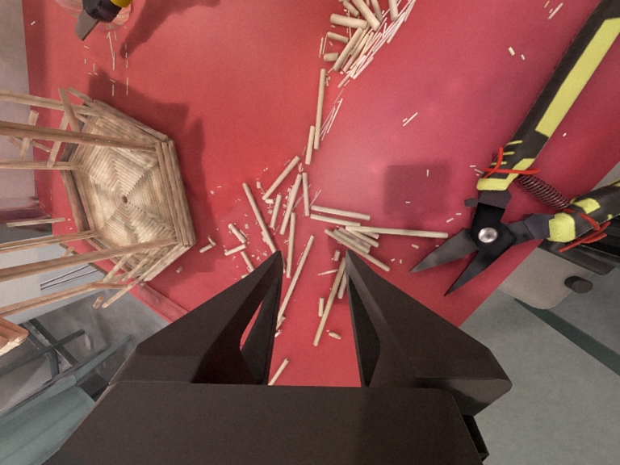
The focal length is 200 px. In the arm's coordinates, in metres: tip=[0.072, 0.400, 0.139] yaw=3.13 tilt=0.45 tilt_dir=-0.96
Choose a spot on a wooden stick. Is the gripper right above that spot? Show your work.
Wooden stick: at (337, 281)
Going straight down, the gripper lands at: (339, 228)
Gap right in the picture ≈ 0.001 m
Gap up in the picture ≈ -0.054 m
Picture right, in the arm's axes = (cos(yaw), sin(yaw)) = (cos(3.13), sin(3.13)) = (-1.000, 0.012)
Picture up, in the arm's axes = (-sin(yaw), cos(yaw)) = (-0.012, -1.000)
Move = gap right × picture right + gap up × picture up = 0.001 × (-1.000, 0.012) + (-0.054) × (-0.012, -1.000) = (0.000, 0.054) m
New position = tip + move = (0.072, 0.400) + (0.000, 0.054) = (0.072, 0.454) m
Length of the move = √(0.000² + 0.054²) = 0.054 m
Lined up (within 0.02 m)? 0.054 ≥ 0.02, so no
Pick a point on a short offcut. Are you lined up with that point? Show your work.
Short offcut: at (375, 22)
Going straight down, the gripper lands at: (339, 228)
Gap right in the picture ≈ 0.027 m
Gap up in the picture ≈ 0.156 m
Picture right, in the arm's axes = (cos(yaw), sin(yaw)) = (cos(3.13), sin(3.13)) = (-1.000, 0.012)
Picture up, in the arm's axes = (-sin(yaw), cos(yaw)) = (-0.012, -1.000)
Move = gap right × picture right + gap up × picture up = 0.027 × (-1.000, 0.012) + 0.156 × (-0.012, -1.000) = (-0.029, -0.156) m
New position = tip + move = (0.072, 0.400) + (-0.029, -0.156) = (0.043, 0.244) m
Length of the move = √((-0.029)² + (-0.156)²) = 0.159 m
Lined up (within 0.02 m)? 0.159 ≥ 0.02, so no
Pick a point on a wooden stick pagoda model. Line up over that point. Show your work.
Wooden stick pagoda model: at (138, 198)
Going straight down, the gripper lands at: (339, 228)
Gap right in the picture ≈ -0.262 m
Gap up in the picture ≈ 0.032 m
Picture right, in the arm's axes = (cos(yaw), sin(yaw)) = (cos(3.13), sin(3.13)) = (-1.000, 0.012)
Picture up, in the arm's axes = (-sin(yaw), cos(yaw)) = (-0.012, -1.000)
Move = gap right × picture right + gap up × picture up = -0.262 × (-1.000, 0.012) + 0.032 × (-0.012, -1.000) = (0.262, -0.035) m
New position = tip + move = (0.072, 0.400) + (0.262, -0.035) = (0.334, 0.365) m
Length of the move = √(0.262² + (-0.035)²) = 0.264 m
Already lined up (within 0.02 m)? 0.264 ≥ 0.02, so no
